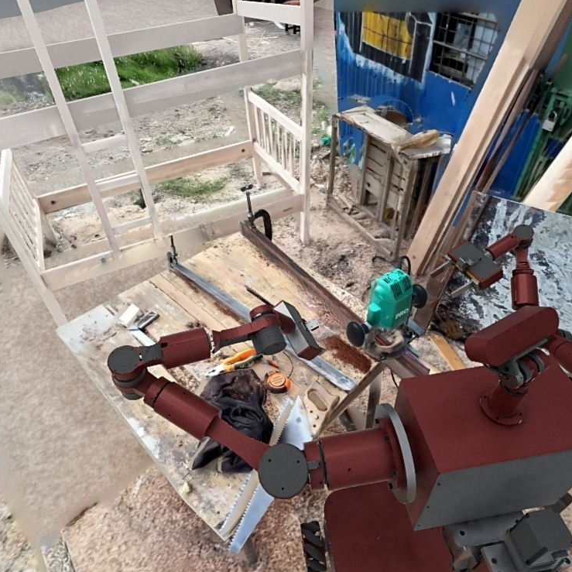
the orange tape measure at (275, 382) camera depth:
1.28 meters
sensor-to-grey metal bar at (217, 293) distance:
1.60 meters
spatial distance the long brown beam at (343, 315) to the orange tape measure at (275, 382):
0.34 meters
deeper object, the green plunge router at (388, 306) vs the pliers at (235, 366):
the pliers
distance camera to the long brown beam at (343, 315):
1.43 meters
